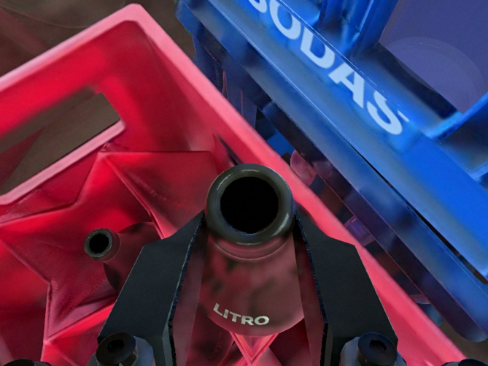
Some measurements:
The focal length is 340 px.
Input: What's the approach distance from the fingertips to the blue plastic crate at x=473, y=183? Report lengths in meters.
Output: 0.061 meters
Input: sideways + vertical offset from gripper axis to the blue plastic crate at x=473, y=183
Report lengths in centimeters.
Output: right: 11.7 centimeters / down: 1.9 centimeters
